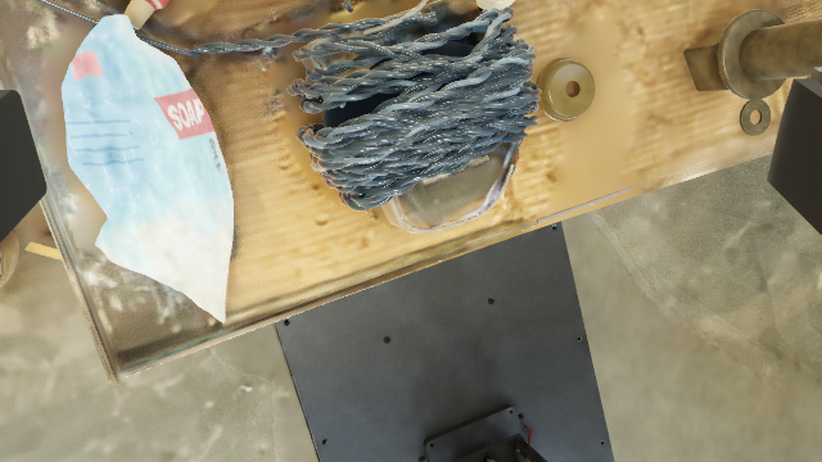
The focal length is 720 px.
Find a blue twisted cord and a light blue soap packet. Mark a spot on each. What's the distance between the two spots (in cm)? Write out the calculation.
Blue twisted cord: pixel (421, 134), depth ≈ 38.7 cm
Light blue soap packet: pixel (168, 155), depth ≈ 37.4 cm
Offset across the image ≈ 13.2 cm
Depth offset = 38.7 - 37.4 = 1.3 cm
Straight-line distance = √(offset across the image² + depth offset²) = √(13.2² + 1.3²) = 13.3 cm
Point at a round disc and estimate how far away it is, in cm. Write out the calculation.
Location: (568, 105)
Edges: (542, 111), (586, 66)
Size in pixels = √((586 - 542)² + (111 - 66)²) = 63 px
Actual size ≈ 4.2 cm
Depth = focal length × actual size / size in pixels = 720 × 4.2 / 63 = 48.0 cm
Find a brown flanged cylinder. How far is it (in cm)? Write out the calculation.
Location: (763, 59)
Edges: (752, 9), (752, 99)
Size in pixels = 99 - 9 = 90 px
Actual size ≈ 5.9 cm
Depth = focal length × actual size / size in pixels = 720 × 5.9 / 90 = 47.2 cm
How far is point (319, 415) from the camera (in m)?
1.14
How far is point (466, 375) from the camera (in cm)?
120.8
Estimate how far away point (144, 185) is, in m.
0.38
